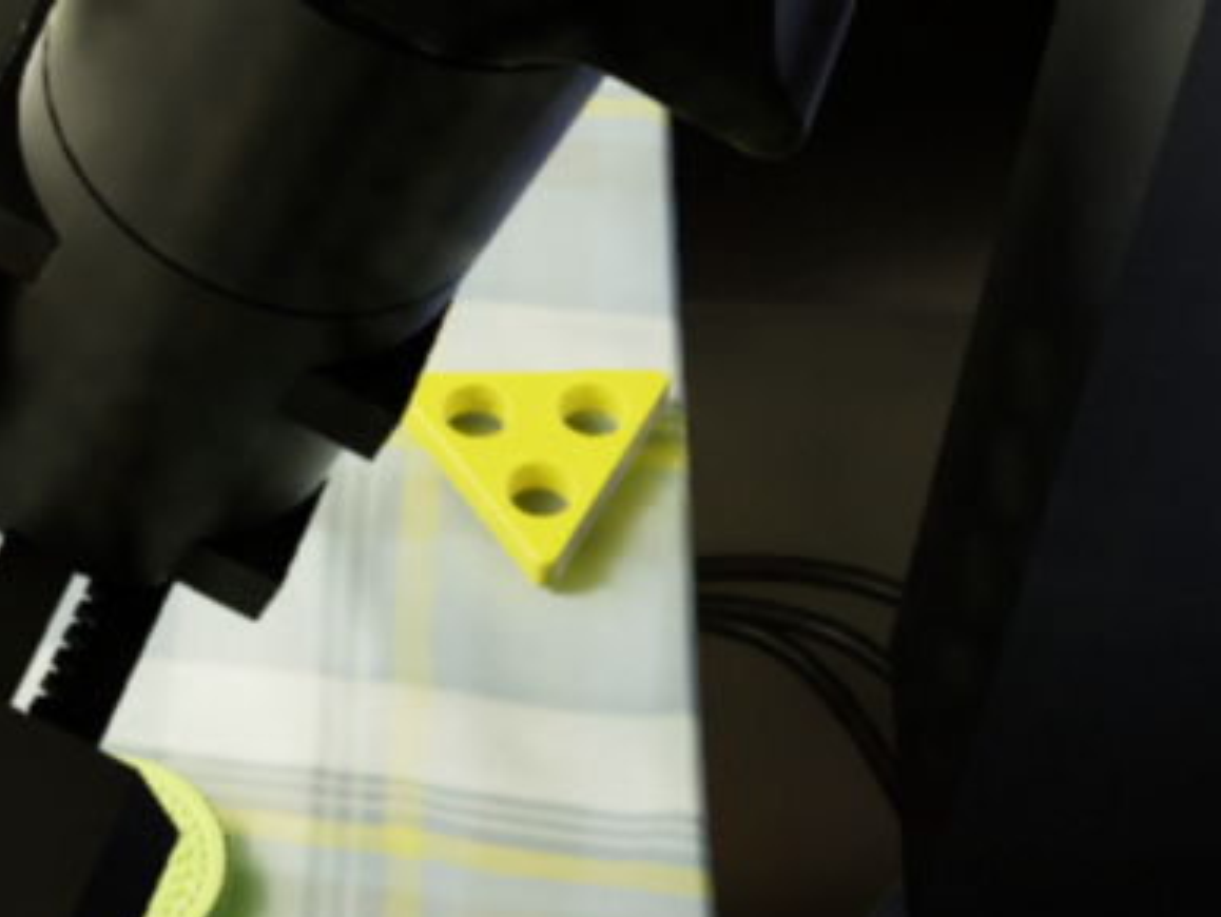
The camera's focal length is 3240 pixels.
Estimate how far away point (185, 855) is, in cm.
55.3
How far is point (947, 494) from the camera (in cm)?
115.2
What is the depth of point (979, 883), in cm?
114.5
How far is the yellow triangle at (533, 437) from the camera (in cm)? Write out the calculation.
Actual size ≈ 4.2 cm
Edges: (431, 373), (613, 487)
Apparent size = √((613 − 431)² + (487 − 373)²) = 215 px
Distance = focal length × actual size ÷ apparent size = 3240 × 4.2 ÷ 215 = 63.3 cm
